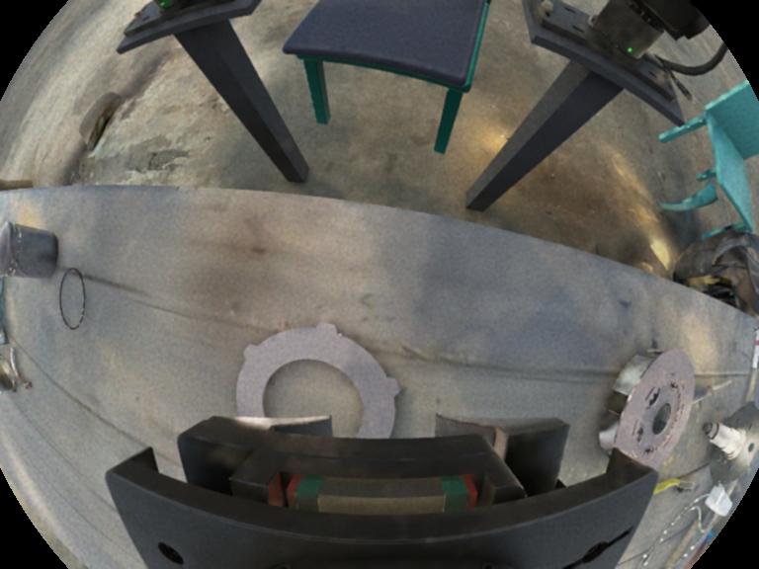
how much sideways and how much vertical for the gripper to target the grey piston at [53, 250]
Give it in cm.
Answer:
Move 34.0 centimeters left and 10.5 centimeters up to align with the grey piston at [53, 250].
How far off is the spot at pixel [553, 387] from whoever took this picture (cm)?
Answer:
Approximately 16.1 centimeters.
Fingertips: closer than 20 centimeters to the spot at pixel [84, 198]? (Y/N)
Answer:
N
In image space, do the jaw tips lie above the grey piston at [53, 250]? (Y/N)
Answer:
N.
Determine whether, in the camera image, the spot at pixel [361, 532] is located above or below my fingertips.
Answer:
The spot at pixel [361, 532] appears below the fingertips in the camera image.
